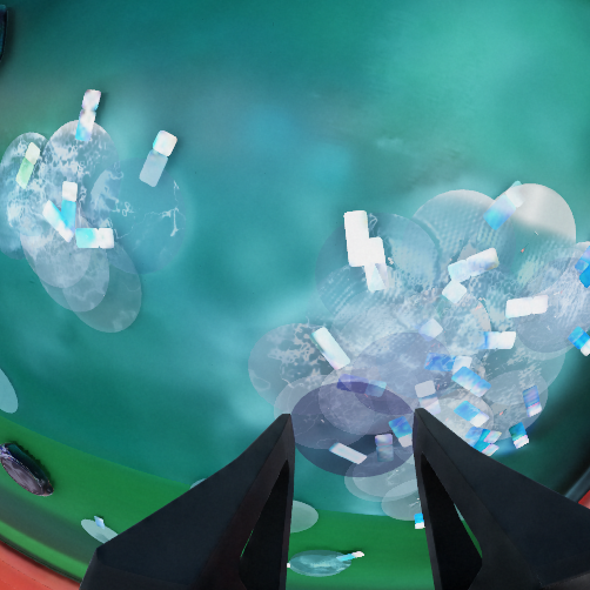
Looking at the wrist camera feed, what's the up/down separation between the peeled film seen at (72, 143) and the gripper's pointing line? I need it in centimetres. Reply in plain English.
In end-effector coordinates, the vertical delta from the gripper's pointing axis to the peeled film seen at (72, 143) is 10 cm up.

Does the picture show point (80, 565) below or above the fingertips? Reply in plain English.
In the picture, point (80, 565) is below the fingertips.

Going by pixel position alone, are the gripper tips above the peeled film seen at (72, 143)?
No.

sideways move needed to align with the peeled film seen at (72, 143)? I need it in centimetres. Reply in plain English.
Taken left-right from the claw, the peeled film seen at (72, 143) is located 10 cm left.

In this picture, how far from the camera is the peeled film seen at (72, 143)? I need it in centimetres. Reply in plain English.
The distance from the camera to the peeled film seen at (72, 143) comes out to 10 cm.

